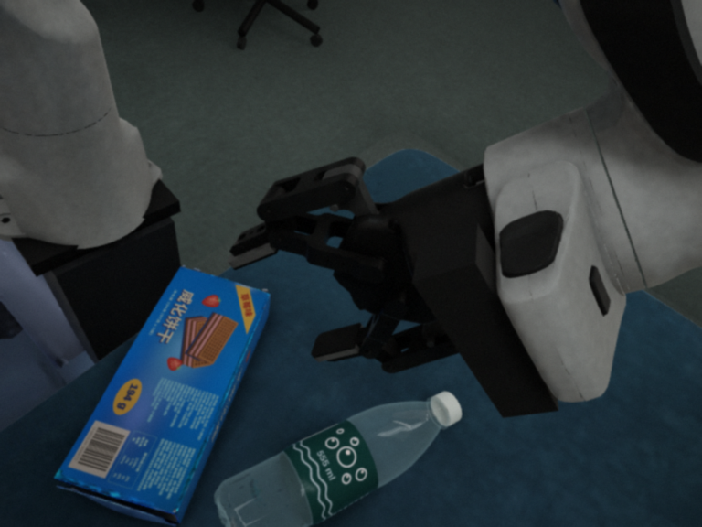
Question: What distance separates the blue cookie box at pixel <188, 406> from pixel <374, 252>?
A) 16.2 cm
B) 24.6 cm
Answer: B

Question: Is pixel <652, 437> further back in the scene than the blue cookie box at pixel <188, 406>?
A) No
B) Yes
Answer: B

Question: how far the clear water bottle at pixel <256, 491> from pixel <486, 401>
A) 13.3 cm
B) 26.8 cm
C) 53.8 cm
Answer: B

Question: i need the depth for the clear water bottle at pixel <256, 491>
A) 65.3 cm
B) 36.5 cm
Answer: B

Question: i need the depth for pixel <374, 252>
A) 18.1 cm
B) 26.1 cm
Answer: B

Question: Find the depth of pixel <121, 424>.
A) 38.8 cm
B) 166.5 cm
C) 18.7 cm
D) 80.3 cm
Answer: A

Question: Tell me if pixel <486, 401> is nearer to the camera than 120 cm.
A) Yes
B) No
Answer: A

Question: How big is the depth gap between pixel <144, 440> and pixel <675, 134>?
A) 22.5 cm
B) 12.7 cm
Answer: A

